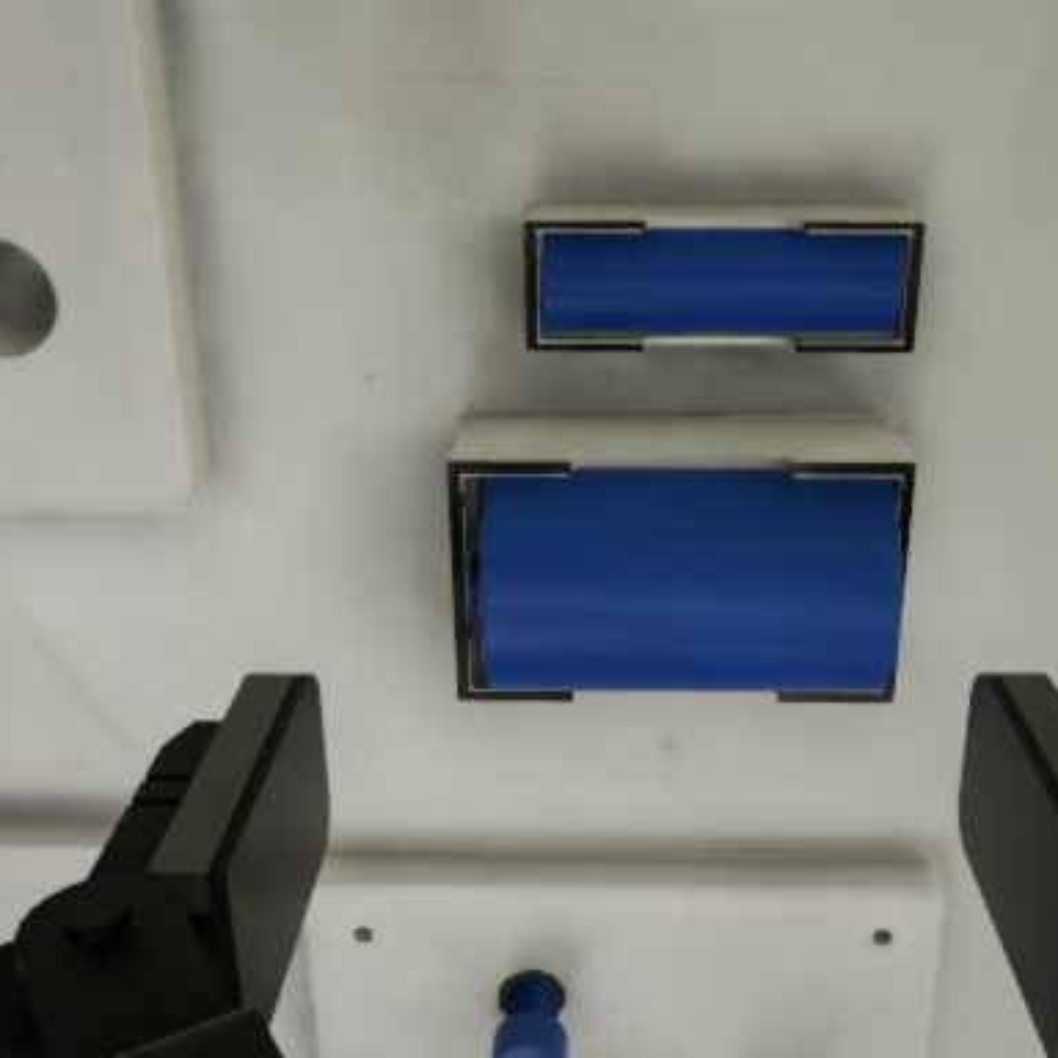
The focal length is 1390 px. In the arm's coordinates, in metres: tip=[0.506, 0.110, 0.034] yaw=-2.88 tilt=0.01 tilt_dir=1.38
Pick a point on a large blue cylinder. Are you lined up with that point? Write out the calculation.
Large blue cylinder: at (648, 563)
Where the gripper would land: (638, 586)
Error right in the image ≈ 0.002 m
Error up in the image ≈ 0.003 m
Image right, in the arm's axes = (cos(yaw), sin(yaw)) = (cos(-2.88), sin(-2.88)) = (-0.966, -0.259)
Image up, in the arm's axes = (-sin(yaw), cos(yaw)) = (0.259, -0.966)
Move = error right × image right + error up × image up = 0.002 × (-0.966, -0.259) + 0.003 × (0.259, -0.966) = (-0.001, -0.003) m
Goal = tip + move = (0.506, 0.110) + (-0.001, -0.003) = (0.505, 0.107) m
Length of the move = √((-0.001)² + (-0.003)²) = 0.003 m
Lined up (within 0.02 m)? 0.003 < 0.02, so yes
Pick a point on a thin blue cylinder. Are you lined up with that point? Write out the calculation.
Thin blue cylinder: at (673, 293)
Where the gripper would land: (638, 586)
Error right in the image ≈ 0.005 m
Error up in the image ≈ 0.036 m
Image right, in the arm's axes = (cos(yaw), sin(yaw)) = (cos(-2.88), sin(-2.88)) = (-0.966, -0.259)
Image up, in the arm's axes = (-sin(yaw), cos(yaw)) = (0.259, -0.966)
Move = error right × image right + error up × image up = 0.005 × (-0.966, -0.259) + 0.036 × (0.259, -0.966) = (0.004, -0.036) m
Goal = tip + move = (0.506, 0.110) + (0.004, -0.036) = (0.510, 0.074) m
Length of the move = √(0.004² + (-0.036)²) = 0.036 m
Lined up (within 0.02 m)? 0.036 ≥ 0.02, so no
